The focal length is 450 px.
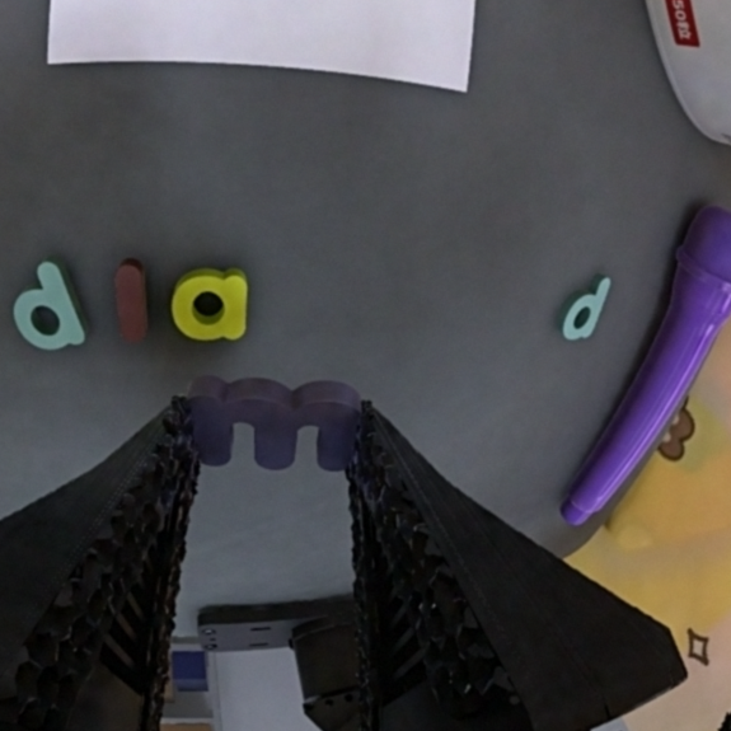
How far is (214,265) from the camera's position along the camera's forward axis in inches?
5.43

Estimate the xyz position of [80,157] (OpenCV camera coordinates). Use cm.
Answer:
(-8.4, -5.9, 10.3)

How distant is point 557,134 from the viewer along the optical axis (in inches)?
5.85

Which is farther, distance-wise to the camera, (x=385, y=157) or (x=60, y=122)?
(x=385, y=157)

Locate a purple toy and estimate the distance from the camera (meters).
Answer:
(713,286), 0.185 meters

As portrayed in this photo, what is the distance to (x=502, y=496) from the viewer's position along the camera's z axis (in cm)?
29.2

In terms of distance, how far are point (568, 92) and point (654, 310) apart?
15.3cm

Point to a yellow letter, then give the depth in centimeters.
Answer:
[233, 328], 14.7 centimeters

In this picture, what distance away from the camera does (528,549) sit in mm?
51

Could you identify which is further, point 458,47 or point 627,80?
point 627,80

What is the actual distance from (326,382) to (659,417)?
9.61 inches

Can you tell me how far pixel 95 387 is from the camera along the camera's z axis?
0.500ft

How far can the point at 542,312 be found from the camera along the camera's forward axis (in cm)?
19.9

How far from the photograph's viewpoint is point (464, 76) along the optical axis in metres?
0.12

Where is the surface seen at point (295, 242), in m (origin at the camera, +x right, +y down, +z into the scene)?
(-0.023, -0.040, 0.142)

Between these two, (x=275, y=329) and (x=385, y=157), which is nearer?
(x=385, y=157)

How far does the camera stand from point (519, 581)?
4.6 cm

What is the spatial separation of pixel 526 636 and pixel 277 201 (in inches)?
5.11

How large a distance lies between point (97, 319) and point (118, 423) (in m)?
0.05
